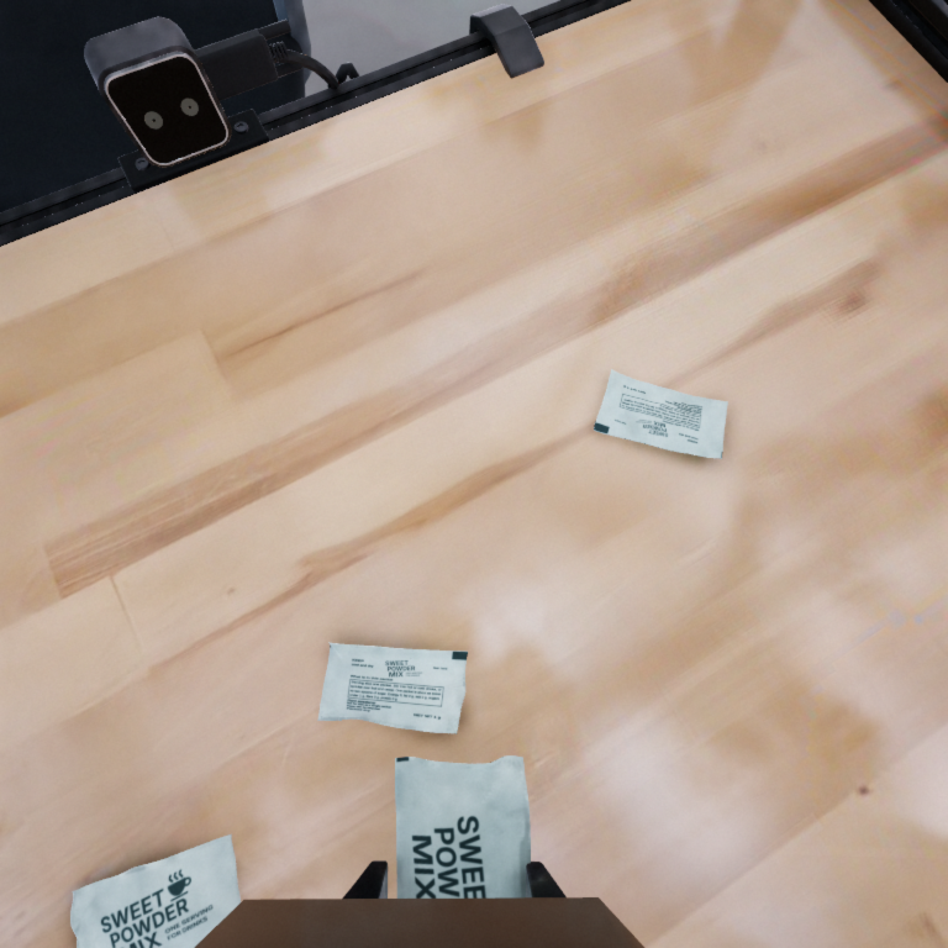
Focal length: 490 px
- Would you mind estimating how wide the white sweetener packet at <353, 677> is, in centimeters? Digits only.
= 3.2
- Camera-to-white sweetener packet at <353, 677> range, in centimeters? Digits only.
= 20.8
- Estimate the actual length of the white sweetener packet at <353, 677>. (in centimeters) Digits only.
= 6.0
